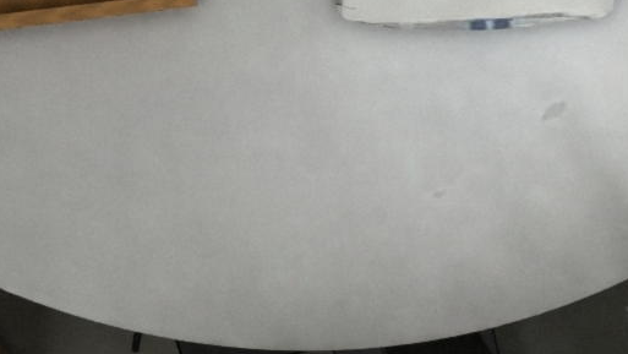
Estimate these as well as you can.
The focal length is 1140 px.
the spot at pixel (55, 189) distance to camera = 69 cm.
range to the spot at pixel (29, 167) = 69 cm.
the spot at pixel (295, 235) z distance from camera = 70 cm.
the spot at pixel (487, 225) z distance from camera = 70 cm.
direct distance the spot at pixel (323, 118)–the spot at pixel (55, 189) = 16 cm.
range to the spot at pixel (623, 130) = 70 cm.
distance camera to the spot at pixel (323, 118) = 69 cm.
